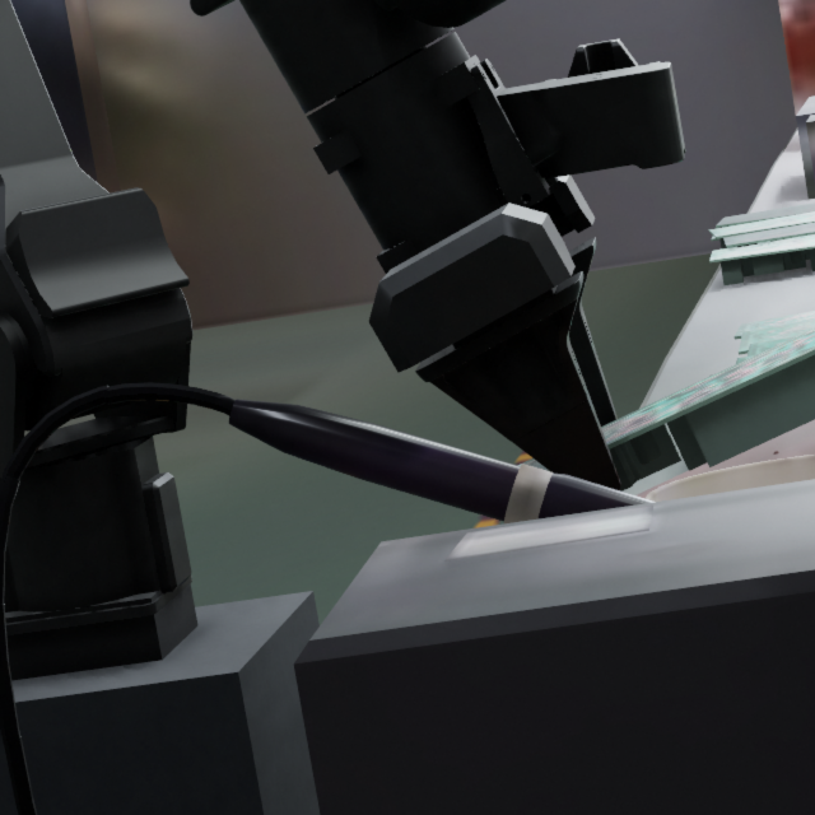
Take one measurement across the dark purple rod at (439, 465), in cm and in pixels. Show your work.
Real span ≈ 1.5 cm
Edge pixels: (430, 499), (445, 444)
Span in pixels = √((445 − 430)² + (499 − 444)²) = 57 px
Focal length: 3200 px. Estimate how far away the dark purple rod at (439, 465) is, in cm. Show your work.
Distance = focal length × real span / span in pixels = 3200 × 1.5 / 57 = 84.2 cm
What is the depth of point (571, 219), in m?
1.124
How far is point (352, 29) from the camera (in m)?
1.031
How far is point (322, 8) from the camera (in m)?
1.030
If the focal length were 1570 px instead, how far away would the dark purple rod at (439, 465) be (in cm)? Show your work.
Distance = focal length × real span / span in pixels = 1570 × 1.5 / 57 = 41.3 cm
